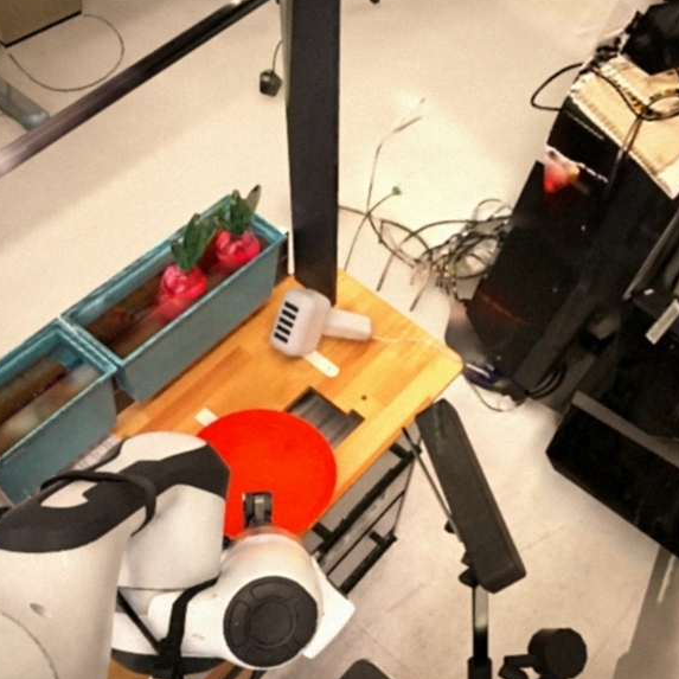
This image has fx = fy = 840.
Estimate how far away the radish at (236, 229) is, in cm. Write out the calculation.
Physical size ≈ 9.0 cm
Edges: (235, 262), (238, 189)
Size in pixels = √((238 - 235)² + (262 - 189)²) = 73 px
Depth = focal length · physical size / size in pixels = 840 · 9.0 / 73 = 103.6 cm
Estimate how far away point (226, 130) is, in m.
2.144
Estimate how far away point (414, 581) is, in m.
1.623
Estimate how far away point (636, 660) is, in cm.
160.7
